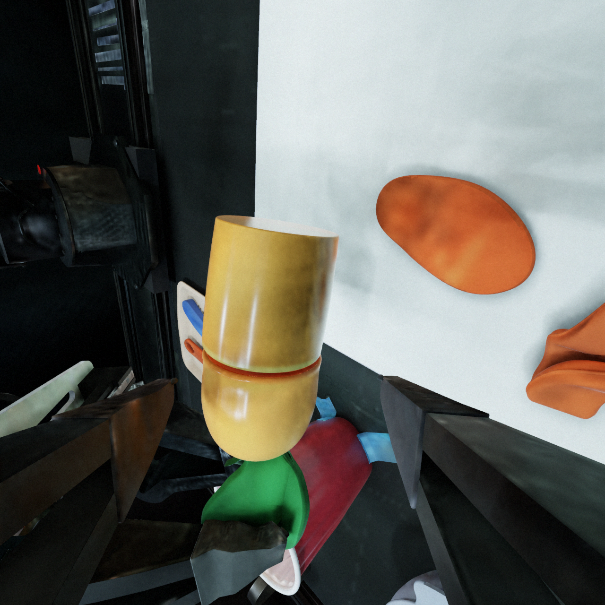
If you stretched a string from point (x=570, y=418) straight to point (x=98, y=497), how long would it be?
[A] 21.2 cm
[B] 88.4 cm
[C] 43.3 cm
[D] 10.4 cm
A
If you stretched a string from point (x=37, y=399) straight to point (x=579, y=433), how long would it be?
[A] 53.3 cm
[B] 26.7 cm
[C] 106.5 cm
[D] 212.9 cm
B
If you stretched a string from point (x=212, y=245) straight to point (x=589, y=426), how long would it be?
[A] 44.4 cm
[B] 20.3 cm
B
Of the two, point (x=589, y=426) and point (x=600, y=547), which one is farther back?
[A] point (x=600, y=547)
[B] point (x=589, y=426)
B
